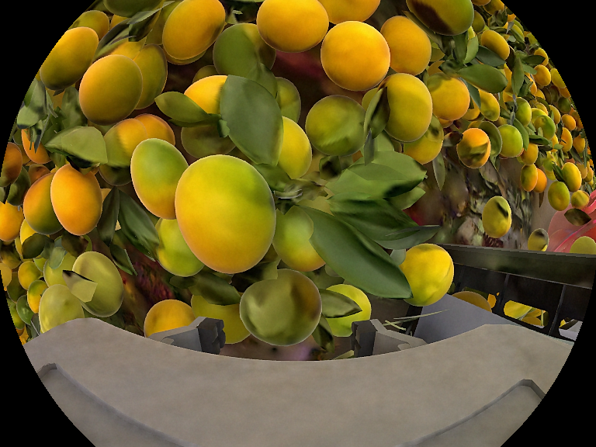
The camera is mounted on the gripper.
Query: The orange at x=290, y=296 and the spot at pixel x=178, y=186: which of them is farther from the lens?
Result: the orange at x=290, y=296
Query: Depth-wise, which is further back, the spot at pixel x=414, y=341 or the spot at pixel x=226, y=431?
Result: the spot at pixel x=414, y=341
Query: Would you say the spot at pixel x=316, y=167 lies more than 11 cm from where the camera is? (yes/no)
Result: yes
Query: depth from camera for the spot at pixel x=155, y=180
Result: about 8.8 cm
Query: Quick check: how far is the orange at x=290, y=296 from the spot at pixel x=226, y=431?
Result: about 8.7 cm
